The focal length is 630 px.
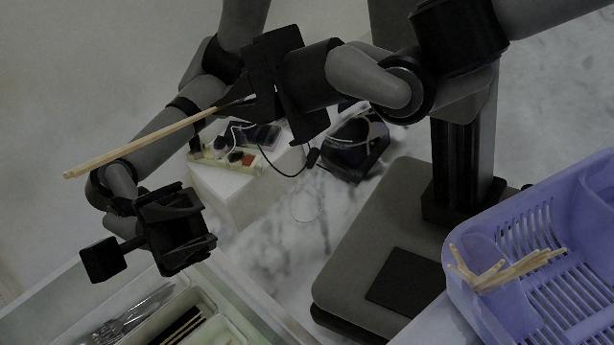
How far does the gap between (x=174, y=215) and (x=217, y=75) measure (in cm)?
35.0

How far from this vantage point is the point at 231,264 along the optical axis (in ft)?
3.40

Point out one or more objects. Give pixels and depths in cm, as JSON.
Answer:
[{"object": "purple dish rack", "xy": [582, 189], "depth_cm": 67.6}, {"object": "black container", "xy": [368, 143], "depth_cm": 185.5}, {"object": "white tray", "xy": [191, 301], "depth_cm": 118.8}]

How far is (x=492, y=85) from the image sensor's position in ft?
3.82

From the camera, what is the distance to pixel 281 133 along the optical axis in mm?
1811

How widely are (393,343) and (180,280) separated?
2.175ft

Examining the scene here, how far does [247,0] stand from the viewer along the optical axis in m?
0.89

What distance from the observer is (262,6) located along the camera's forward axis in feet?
2.99

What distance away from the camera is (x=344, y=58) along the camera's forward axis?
0.51 metres

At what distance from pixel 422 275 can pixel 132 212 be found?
746mm

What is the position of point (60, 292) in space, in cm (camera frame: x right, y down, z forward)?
(-44.2, 21.6, 113.0)

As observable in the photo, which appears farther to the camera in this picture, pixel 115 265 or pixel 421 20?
pixel 115 265

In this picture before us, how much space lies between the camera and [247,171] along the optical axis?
172.1cm

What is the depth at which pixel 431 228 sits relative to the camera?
1.45 m

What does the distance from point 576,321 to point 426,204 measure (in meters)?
0.76

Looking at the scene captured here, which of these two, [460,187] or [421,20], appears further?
[460,187]

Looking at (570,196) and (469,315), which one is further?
(570,196)

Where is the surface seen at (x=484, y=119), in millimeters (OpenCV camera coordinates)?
(332, -100, 1181)
